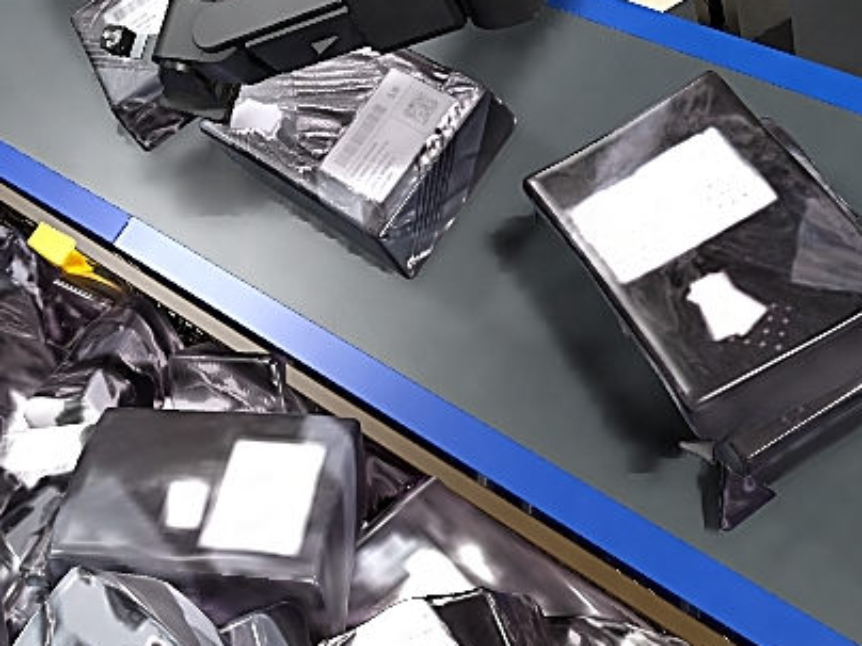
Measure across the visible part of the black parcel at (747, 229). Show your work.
Physical size ≈ 30.9 cm
Endpoints: (666, 96), (842, 383)
Apparent size = sqrt((842 - 666)^2 + (383 - 96)^2) = 337 px
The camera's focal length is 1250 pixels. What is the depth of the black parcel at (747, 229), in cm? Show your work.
Depth = focal length * physical size / apparent size = 1250 * 30.9 / 337 = 114.6 cm
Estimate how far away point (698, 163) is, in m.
1.16
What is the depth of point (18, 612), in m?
1.32
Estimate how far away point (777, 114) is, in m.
1.41
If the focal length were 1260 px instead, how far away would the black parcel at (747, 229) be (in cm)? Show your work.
Depth = focal length * physical size / apparent size = 1260 * 30.9 / 337 = 115.5 cm
